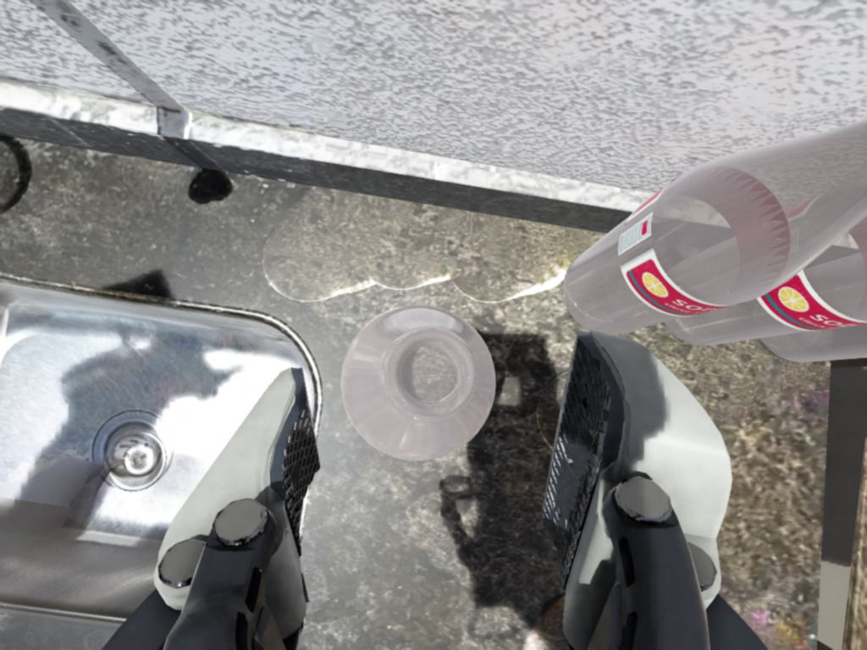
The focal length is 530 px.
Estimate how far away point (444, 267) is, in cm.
48.7
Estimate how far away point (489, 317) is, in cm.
48.3
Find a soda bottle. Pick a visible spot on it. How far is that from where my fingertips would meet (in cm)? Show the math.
Where the fingertips would meet: at (435, 373), depth ≈ 13.4 cm
Soda bottle: at (443, 392), depth ≈ 47.1 cm
Forward = object depth - fingertip depth = 47.1 - 13.4 = 33.7 cm
Right of the fingertips ≈ 0.8 cm
Down from the fingertips ≈ 4.7 cm
Total distance = √(forward² + right² + down²) = √(33.7² + 0.8² + 4.7²) = 34.0 cm
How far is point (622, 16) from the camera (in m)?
0.256
